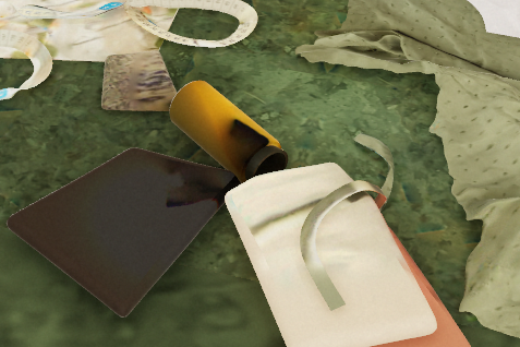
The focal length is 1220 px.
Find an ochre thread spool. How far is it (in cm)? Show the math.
Pixel: (210, 116)
Edge pixels: (210, 154), (245, 114)
Span in pixels = sqrt((245 - 210)**2 + (154 - 114)**2) = 53 px
Real span ~ 4.9 cm
Distance = focal length * real span / span in pixels = 1220 * 4.9 / 53 = 112.8 cm
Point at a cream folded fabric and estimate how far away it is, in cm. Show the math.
Pixel: (274, 226)
Edge pixels: (262, 289), (391, 234)
Span in pixels = sqrt((391 - 262)**2 + (289 - 234)**2) = 140 px
Real span ~ 12.0 cm
Distance = focal length * real span / span in pixels = 1220 * 12.0 / 140 = 104.6 cm
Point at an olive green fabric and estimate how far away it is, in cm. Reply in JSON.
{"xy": [401, 33], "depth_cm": 127.5}
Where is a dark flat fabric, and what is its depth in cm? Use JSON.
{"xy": [142, 213], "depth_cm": 105.4}
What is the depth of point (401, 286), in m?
0.974
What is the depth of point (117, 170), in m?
1.087
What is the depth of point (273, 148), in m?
1.084
